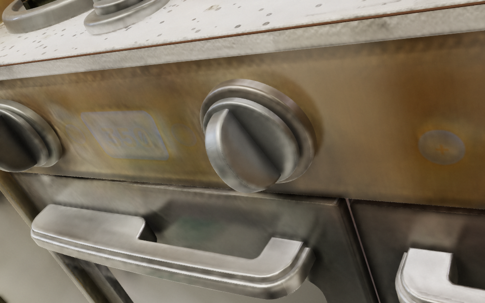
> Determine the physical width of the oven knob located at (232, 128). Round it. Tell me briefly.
The real width of the oven knob located at (232, 128) is roughly 0.04 m.
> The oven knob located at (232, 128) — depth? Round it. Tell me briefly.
The range from the camera to the oven knob located at (232, 128) is 0.23 m.
